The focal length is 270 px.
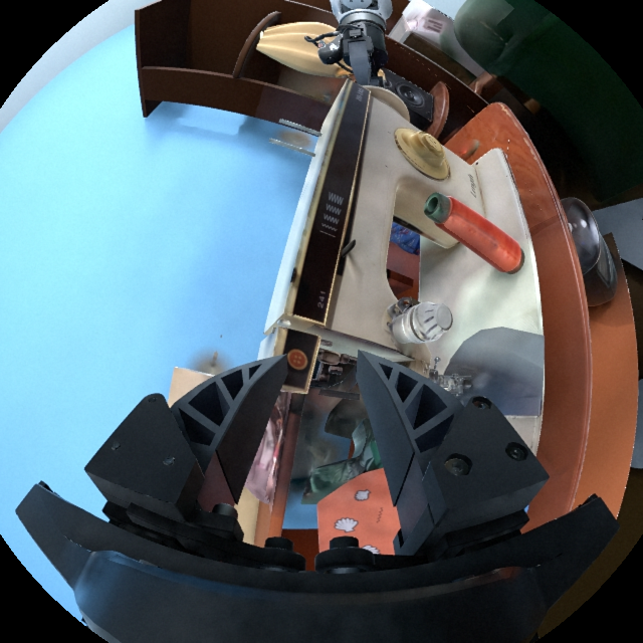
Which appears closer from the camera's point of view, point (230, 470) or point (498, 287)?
point (230, 470)

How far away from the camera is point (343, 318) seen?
0.555 ft

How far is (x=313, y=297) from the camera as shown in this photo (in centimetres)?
15.9

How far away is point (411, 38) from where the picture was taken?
48.9cm

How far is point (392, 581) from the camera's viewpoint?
0.027 metres

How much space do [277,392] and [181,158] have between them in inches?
32.36

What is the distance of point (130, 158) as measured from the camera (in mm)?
550

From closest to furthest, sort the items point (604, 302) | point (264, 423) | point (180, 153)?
point (264, 423), point (604, 302), point (180, 153)

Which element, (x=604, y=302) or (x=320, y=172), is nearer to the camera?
(x=320, y=172)

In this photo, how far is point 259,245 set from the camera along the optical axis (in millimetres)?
651

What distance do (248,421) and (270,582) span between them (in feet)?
0.178

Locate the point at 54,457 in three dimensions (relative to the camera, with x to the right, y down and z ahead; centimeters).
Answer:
(-66.3, 33.8, 35.3)

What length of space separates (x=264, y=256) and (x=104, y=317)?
43.2cm

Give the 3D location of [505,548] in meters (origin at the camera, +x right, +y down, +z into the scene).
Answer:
(0.034, 0.041, 0.027)

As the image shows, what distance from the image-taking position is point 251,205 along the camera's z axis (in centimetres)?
66.3

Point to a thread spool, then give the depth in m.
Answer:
(473, 233), 0.177 m

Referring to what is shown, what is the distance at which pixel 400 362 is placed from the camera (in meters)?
0.220

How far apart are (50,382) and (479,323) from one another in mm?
851
